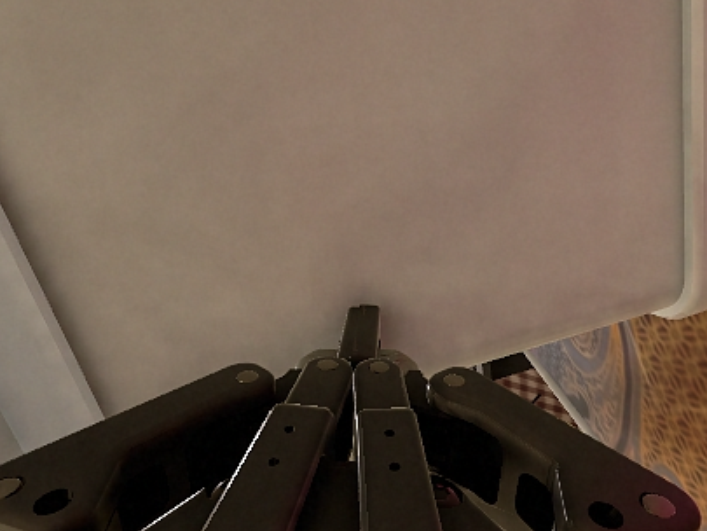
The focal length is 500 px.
As for pixel column 287, row 224 and pixel column 543, row 442, the farther away is pixel column 287, row 224.
From where the picture was taken, pixel column 330, row 240 is about 0.165 m away.
Seen from the camera, pixel column 524, row 74 lies at a depth of 0.159 m.
Pixel column 355, row 13 lies at roughly 0.149 m from the camera.
The vector from pixel column 330, row 240 to pixel column 355, row 13 has a length of 0.067 m.
The camera depth at pixel column 16, row 186 is 0.150 m.
The z-distance from the camera to pixel column 583, row 194 is 0.172 m.
Measured in 3D, the distance from pixel column 583, row 194 to pixel column 287, row 224 is 0.104 m.
